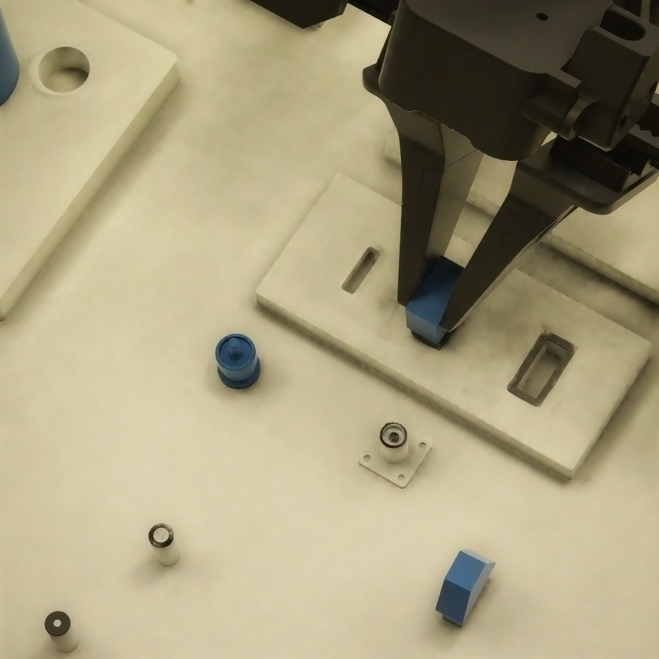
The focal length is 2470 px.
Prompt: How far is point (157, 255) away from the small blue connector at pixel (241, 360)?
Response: 53 mm

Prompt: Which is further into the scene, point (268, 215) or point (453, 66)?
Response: point (268, 215)

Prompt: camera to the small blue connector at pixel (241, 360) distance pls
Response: 766 mm

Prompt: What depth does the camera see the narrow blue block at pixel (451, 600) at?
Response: 726 mm

